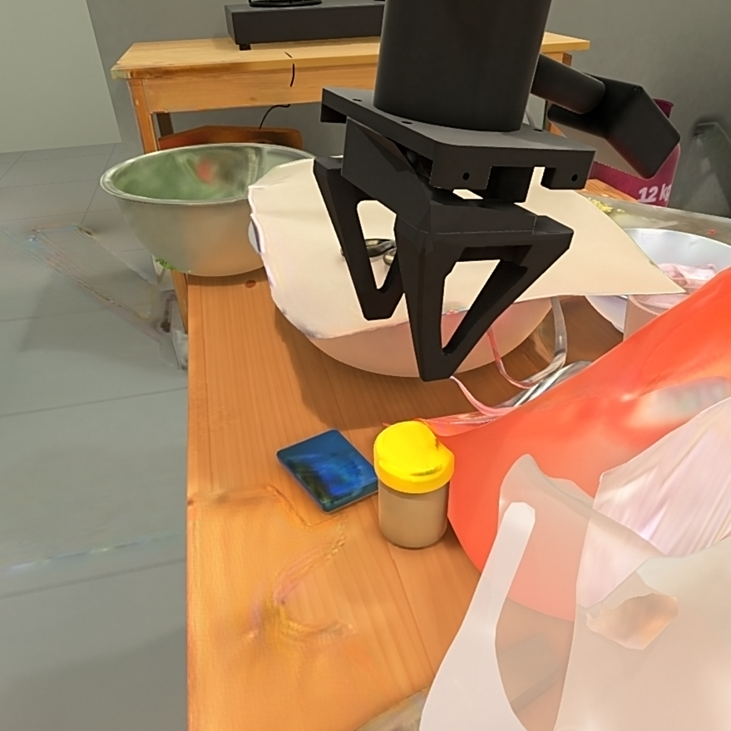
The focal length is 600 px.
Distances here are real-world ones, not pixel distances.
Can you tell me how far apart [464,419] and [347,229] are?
0.166 m

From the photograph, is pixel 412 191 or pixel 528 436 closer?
pixel 412 191

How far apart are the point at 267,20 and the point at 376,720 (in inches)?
68.93

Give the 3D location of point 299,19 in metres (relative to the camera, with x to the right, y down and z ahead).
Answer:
(-0.175, -0.921, 1.636)

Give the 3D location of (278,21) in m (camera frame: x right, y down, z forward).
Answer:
(-0.231, -0.911, 1.626)

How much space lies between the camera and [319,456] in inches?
15.62

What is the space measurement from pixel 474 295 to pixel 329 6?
5.235 ft

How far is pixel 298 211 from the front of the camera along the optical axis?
49.7cm

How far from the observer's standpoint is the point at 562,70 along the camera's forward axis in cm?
23.8

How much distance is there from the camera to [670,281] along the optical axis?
0.417m

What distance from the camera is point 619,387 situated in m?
0.263

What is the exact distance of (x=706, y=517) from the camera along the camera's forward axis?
21.5 cm

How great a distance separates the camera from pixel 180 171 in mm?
741

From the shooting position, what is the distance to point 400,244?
0.212 metres

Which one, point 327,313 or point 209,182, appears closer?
point 327,313

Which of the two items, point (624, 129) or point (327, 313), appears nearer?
point (624, 129)

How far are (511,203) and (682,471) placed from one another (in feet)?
0.395
